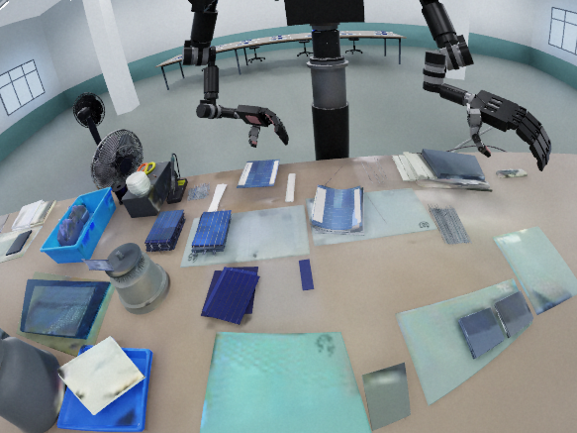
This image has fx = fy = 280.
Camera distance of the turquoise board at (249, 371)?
About 56.5 cm.

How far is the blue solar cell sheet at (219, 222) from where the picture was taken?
About 91.0 cm.

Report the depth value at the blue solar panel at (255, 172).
About 118.2 cm.

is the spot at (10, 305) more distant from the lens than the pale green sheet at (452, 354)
Yes.

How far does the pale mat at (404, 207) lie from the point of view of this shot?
About 91.1 cm.

